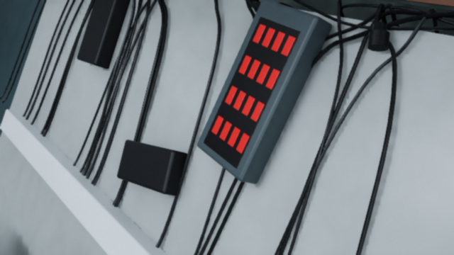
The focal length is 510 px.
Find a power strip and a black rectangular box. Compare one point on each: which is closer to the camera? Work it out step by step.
Power strip: at (247, 151), depth ≈ 57.2 cm
Black rectangular box: at (100, 44), depth ≈ 90.6 cm
Depths: 57.2 < 90.6
Answer: power strip
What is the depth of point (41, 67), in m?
1.172
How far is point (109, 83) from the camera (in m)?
0.912
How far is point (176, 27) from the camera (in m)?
0.791
